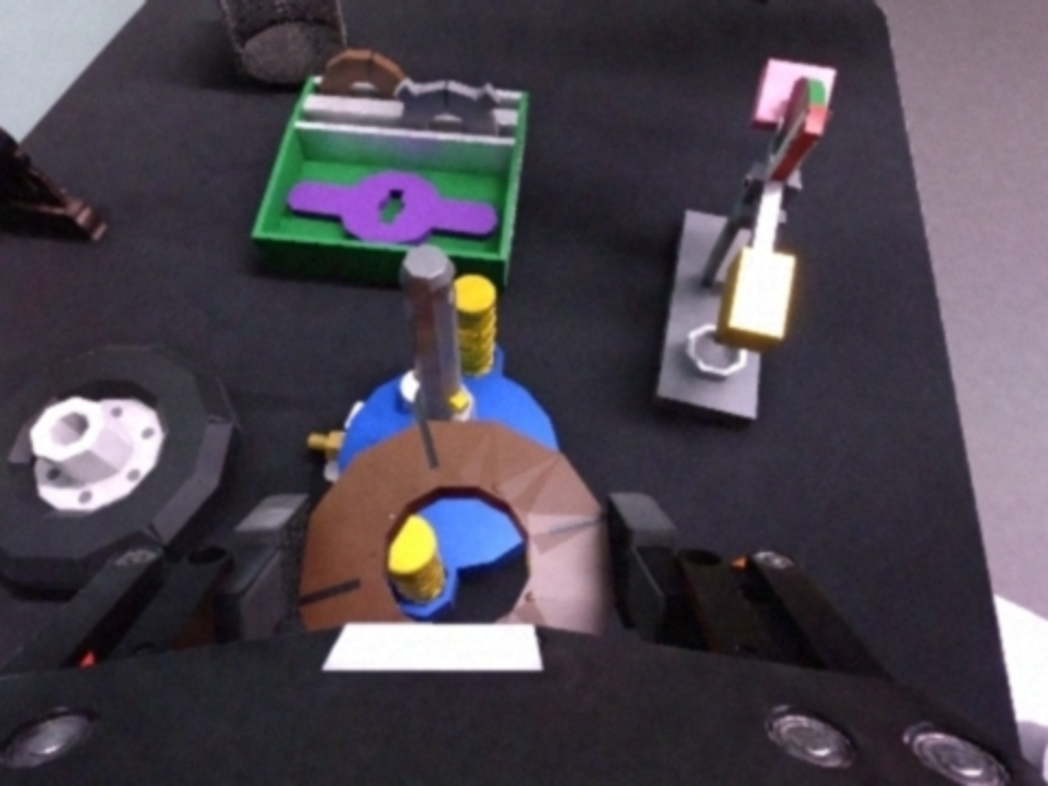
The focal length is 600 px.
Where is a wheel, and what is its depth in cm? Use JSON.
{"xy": [49, 468], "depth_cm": 26.9}
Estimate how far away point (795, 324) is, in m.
0.333
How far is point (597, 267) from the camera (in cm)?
35.4
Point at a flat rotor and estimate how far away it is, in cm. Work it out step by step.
Location: (483, 103)
Edges: (404, 103), (493, 110)
Size in the image = sqrt((493 - 404)^2 + (110 - 103)^2) = 89 px
Actual size ≈ 5.1 cm
Depth = focal length * actual size / size in the image = 600 * 5.1 / 89 = 34.4 cm
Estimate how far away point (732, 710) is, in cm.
5.0
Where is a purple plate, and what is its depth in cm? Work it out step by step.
Location: (426, 208)
Edges: (290, 209), (495, 209)
Size in the image = 495 - 290 = 205 px
Actual size ≈ 11.9 cm
Depth = focal length * actual size / size in the image = 600 * 11.9 / 205 = 34.8 cm
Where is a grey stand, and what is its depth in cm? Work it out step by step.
Location: (730, 339)
Edges: (701, 416), (781, 61)
Size in the image = sqrt((781 - 701)^2 + (416 - 61)^2) = 364 px
Actual size ≈ 16.7 cm
Depth = focal length * actual size / size in the image = 600 * 16.7 / 364 = 27.5 cm
